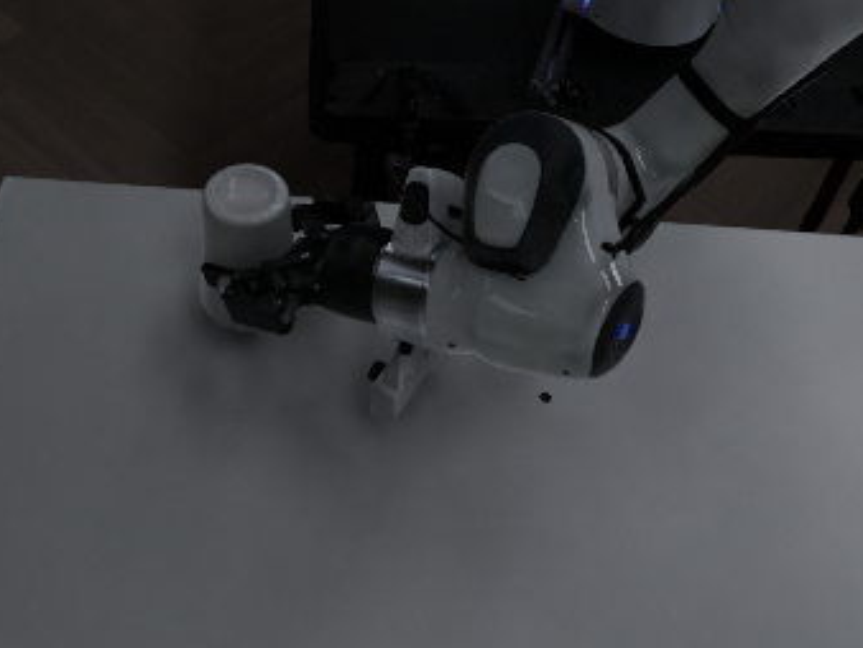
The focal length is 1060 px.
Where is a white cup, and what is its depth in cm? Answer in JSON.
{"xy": [254, 205], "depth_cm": 82.9}
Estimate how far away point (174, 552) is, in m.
0.78
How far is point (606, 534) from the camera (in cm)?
80.8
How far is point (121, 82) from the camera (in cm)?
225.9
